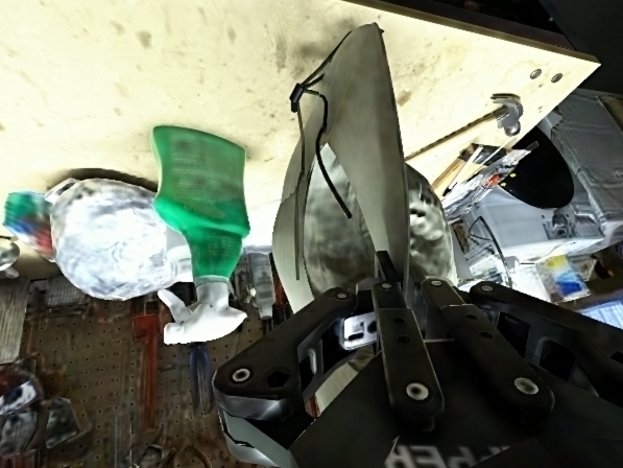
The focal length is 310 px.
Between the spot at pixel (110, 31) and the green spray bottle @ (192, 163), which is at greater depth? The green spray bottle @ (192, 163).
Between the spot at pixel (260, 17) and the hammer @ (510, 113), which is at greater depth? The hammer @ (510, 113).
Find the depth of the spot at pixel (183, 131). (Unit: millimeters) Around 420 millimeters.
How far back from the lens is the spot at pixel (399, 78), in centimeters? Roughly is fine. Around 41 centimeters.
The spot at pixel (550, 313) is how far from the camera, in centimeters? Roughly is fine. Around 9 centimeters.
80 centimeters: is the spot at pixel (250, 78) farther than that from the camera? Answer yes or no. No.
